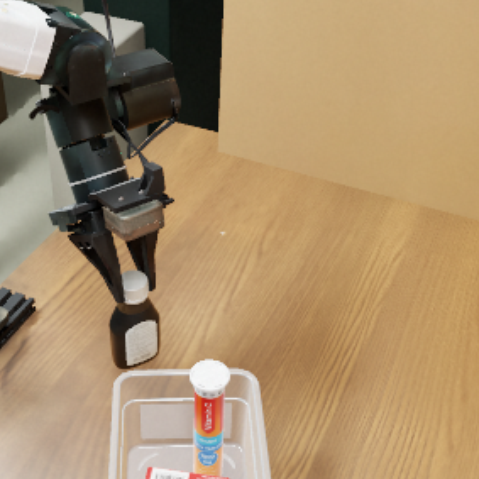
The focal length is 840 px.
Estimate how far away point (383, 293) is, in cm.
102.3
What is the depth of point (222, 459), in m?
0.794
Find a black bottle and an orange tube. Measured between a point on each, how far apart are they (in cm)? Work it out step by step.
Black bottle: at (136, 327), depth ~ 84.2 cm
Orange tube: at (215, 403), depth ~ 73.4 cm
Difference in the image plane ~ 8.9 cm
Depth difference = 84.2 - 73.4 = 10.8 cm
Distance = sqrt(difference in the image plane**2 + depth difference**2) = sqrt(8.9**2 + 10.8**2) = 14.0 cm
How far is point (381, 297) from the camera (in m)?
1.018
